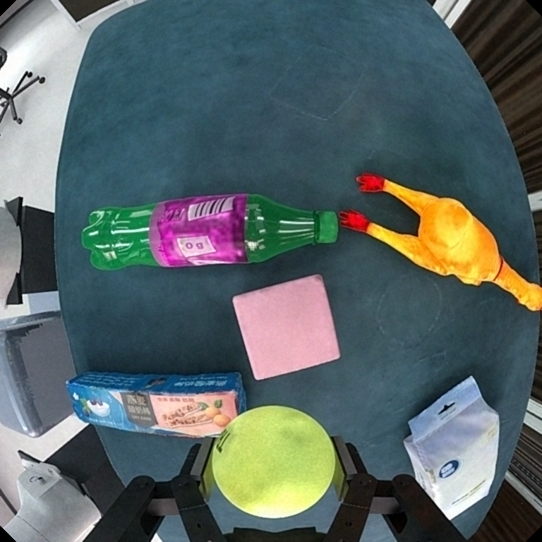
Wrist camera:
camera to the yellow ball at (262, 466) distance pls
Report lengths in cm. 8.8
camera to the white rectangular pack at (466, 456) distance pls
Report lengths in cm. 17.8
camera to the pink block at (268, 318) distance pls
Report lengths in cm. 18.7
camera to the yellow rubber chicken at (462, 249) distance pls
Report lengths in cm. 19.2
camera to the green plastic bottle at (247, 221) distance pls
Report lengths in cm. 19.5
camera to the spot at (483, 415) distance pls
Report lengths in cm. 19.9
